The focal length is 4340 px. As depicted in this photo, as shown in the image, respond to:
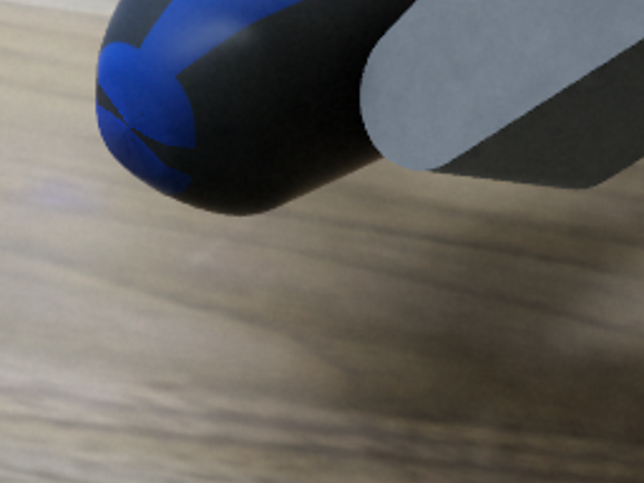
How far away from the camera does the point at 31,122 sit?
2.079 feet

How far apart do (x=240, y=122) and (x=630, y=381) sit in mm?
86

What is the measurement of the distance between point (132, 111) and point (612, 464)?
3.46 inches

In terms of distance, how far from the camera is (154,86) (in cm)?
53.1

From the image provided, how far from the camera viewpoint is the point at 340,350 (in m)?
0.595

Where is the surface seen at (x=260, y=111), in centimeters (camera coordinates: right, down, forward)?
(-0.8, -1.6, 53.1)

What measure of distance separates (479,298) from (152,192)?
0.051 meters

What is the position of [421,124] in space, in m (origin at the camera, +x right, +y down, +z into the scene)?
(0.012, -0.014, 0.530)

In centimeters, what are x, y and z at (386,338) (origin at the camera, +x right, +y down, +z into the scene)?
(0.9, 1.3, 59.7)

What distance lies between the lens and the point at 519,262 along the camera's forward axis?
0.610m

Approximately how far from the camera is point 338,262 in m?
0.610

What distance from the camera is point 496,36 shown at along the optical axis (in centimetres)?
52.4

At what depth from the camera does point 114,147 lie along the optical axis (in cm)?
54.1

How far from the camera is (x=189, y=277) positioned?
606 mm

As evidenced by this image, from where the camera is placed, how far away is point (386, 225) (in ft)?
2.022
